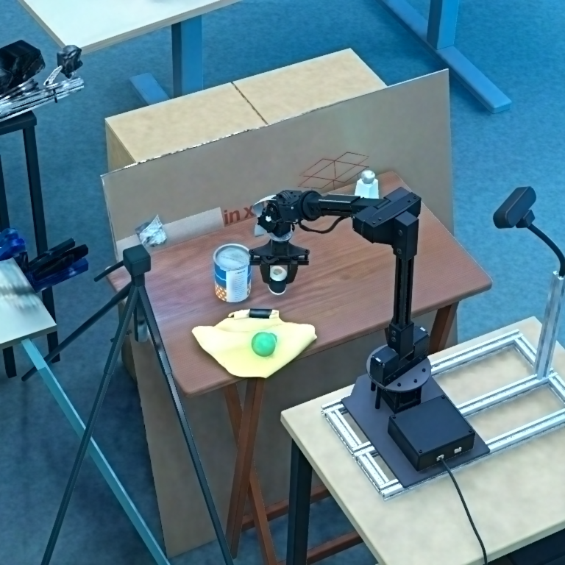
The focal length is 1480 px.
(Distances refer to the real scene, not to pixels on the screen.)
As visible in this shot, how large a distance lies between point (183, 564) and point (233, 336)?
28.58 inches

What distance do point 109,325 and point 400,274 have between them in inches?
55.27

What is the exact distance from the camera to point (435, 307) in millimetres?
2561

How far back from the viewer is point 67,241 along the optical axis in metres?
2.636

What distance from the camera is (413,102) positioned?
2.789 metres

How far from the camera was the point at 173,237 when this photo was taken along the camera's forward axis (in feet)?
8.745

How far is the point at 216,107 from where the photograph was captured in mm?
2949

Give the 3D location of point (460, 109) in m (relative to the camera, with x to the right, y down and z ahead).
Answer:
(0.495, -0.481, 4.122)

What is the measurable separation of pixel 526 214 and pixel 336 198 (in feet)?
0.937

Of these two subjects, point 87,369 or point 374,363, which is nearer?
point 374,363

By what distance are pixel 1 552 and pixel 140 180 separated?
890 millimetres

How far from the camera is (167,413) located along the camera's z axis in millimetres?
2828

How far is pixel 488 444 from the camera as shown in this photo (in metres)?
2.331

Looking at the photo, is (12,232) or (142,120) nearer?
(12,232)

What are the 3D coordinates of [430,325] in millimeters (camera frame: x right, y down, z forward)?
(306, 89, 3053)

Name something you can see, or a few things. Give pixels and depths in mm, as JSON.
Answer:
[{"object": "green pear", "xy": [263, 341], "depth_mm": 2402}, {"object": "sushi roll", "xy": [275, 276], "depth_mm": 2464}, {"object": "can", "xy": [232, 285], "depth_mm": 2516}, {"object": "yellow cloth", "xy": [232, 351], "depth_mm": 2436}]

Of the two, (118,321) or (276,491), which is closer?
(276,491)

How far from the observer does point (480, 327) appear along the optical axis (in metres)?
3.496
